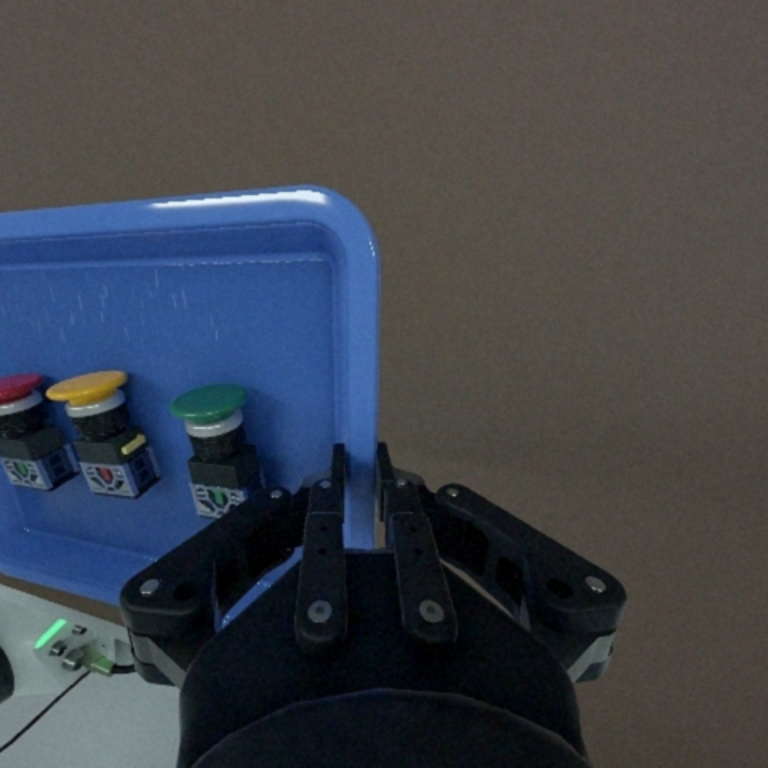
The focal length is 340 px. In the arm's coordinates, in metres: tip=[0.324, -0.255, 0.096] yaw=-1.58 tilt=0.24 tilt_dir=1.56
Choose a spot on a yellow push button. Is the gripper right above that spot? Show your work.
Yellow push button: at (114, 458)
Going straight down, the gripper lands at: (368, 438)
Gap right in the picture ≈ -0.148 m
Gap up in the picture ≈ -0.011 m
Picture right, in the arm's axes = (cos(yaw), sin(yaw)) = (cos(-1.58), sin(-1.58)) = (-0.009, -1.000)
Picture up, in the arm's axes = (-sin(yaw), cos(yaw)) = (1.000, -0.009)
Move = gap right × picture right + gap up × picture up = -0.148 × (-0.009, -1.000) + (-0.011) × (1.000, -0.009) = (-0.010, 0.148) m
New position = tip + move = (0.324, -0.255) + (-0.010, 0.148) = (0.314, -0.107) m
Length of the move = √((-0.010)² + 0.148²) = 0.148 m
Lined up (within 0.02 m)? 0.148 ≥ 0.02, so no
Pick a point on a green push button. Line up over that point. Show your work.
Green push button: at (213, 492)
Going straight down, the gripper lands at: (368, 438)
Gap right in the picture ≈ -0.083 m
Gap up in the picture ≈ -0.025 m
Picture right, in the arm's axes = (cos(yaw), sin(yaw)) = (cos(-1.58), sin(-1.58)) = (-0.009, -1.000)
Picture up, in the arm's axes = (-sin(yaw), cos(yaw)) = (1.000, -0.009)
Move = gap right × picture right + gap up × picture up = -0.083 × (-0.009, -1.000) + (-0.025) × (1.000, -0.009) = (-0.024, 0.083) m
New position = tip + move = (0.324, -0.255) + (-0.024, 0.083) = (0.300, -0.172) m
Length of the move = √((-0.024)² + 0.083²) = 0.086 m
Lined up before the move (within 0.02 m)? 0.086 ≥ 0.02, so no
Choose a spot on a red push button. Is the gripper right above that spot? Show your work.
Red push button: at (26, 432)
Going straight down, the gripper lands at: (368, 438)
Gap right in the picture ≈ -0.225 m
Gap up in the picture ≈ -0.006 m
Picture right, in the arm's axes = (cos(yaw), sin(yaw)) = (cos(-1.58), sin(-1.58)) = (-0.009, -1.000)
Picture up, in the arm's axes = (-sin(yaw), cos(yaw)) = (1.000, -0.009)
Move = gap right × picture right + gap up × picture up = -0.225 × (-0.009, -1.000) + (-0.006) × (1.000, -0.009) = (-0.004, 0.225) m
New position = tip + move = (0.324, -0.255) + (-0.004, 0.225) = (0.320, -0.030) m
Length of the move = √((-0.004)² + 0.225²) = 0.225 m
Lined up (within 0.02 m)? 0.225 ≥ 0.02, so no
